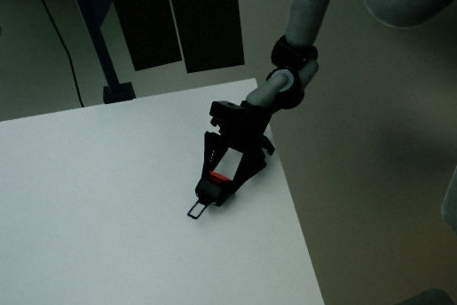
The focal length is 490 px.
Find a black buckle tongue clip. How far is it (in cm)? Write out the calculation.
Location: (219, 186)
Edge pixels: (195, 191), (222, 204)
Size in pixels = sqrt((222 - 195)^2 + (204 - 191)^2) = 30 px
True size ≈ 4.8 cm
Distance = focal length * true size / size in pixels = 490 * 4.8 / 30 = 78.4 cm
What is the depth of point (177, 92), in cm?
99.0
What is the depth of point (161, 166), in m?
0.861
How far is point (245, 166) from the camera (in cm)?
76.7
